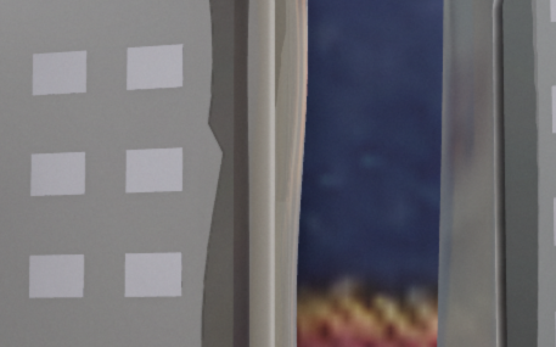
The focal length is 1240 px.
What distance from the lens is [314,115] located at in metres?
0.164

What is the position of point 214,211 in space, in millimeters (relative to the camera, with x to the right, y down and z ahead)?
(-7, 4, 142)

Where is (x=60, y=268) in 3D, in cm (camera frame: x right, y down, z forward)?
(-2.6, 1.1, 14.7)

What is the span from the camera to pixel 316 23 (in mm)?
165

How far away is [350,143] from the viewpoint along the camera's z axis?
162mm

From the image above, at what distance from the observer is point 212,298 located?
0.141 meters

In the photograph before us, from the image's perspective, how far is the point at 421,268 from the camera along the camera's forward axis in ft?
0.517

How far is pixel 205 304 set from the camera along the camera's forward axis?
14.1cm

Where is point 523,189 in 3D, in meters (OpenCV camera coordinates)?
(0.026, 0.002, 0.131)

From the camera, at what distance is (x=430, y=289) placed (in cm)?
15.7

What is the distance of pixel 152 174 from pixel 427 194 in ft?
0.119

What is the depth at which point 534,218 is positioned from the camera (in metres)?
0.130

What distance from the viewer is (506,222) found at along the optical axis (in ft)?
0.429
